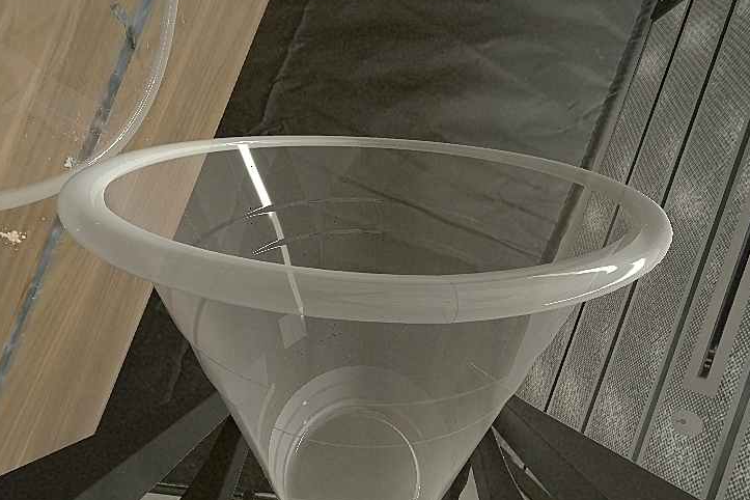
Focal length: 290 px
Input: Teleop check — nudging the hand 0.4 m forward, would it still be short of the spot at pixel x=53, y=224?
Output: No.
Input: Relative to the gripper, how far over to the left or right is the spot at pixel x=53, y=224? I need it in meters.
Output: 0.356 m left.
